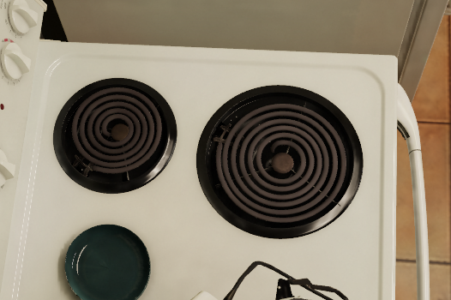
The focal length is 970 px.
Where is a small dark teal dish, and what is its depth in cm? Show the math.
Location: (115, 260)
Edge pixels: (65, 267), (150, 267)
Size in the image = 150 − 65 = 85 px
True size ≈ 12.7 cm
Depth = focal length × true size / size in the image = 970 × 12.7 / 85 = 144.9 cm
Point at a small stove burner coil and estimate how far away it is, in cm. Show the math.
Location: (122, 134)
Edge pixels: (72, 128), (160, 137)
Size in the image = √((160 − 72)² + (137 − 128)²) = 88 px
True size ≈ 13.9 cm
Depth = focal length × true size / size in the image = 970 × 13.9 / 88 = 153.2 cm
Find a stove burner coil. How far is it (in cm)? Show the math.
Location: (278, 163)
Edge pixels: (216, 168), (346, 157)
Size in the image = √((346 − 216)² + (168 − 157)²) = 130 px
True size ≈ 19.2 cm
Depth = focal length × true size / size in the image = 970 × 19.2 / 130 = 143.3 cm
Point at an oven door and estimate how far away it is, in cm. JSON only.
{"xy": [405, 109], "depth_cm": 152.5}
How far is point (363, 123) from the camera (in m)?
1.471
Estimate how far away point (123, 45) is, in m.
1.566
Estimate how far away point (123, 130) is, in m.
1.508
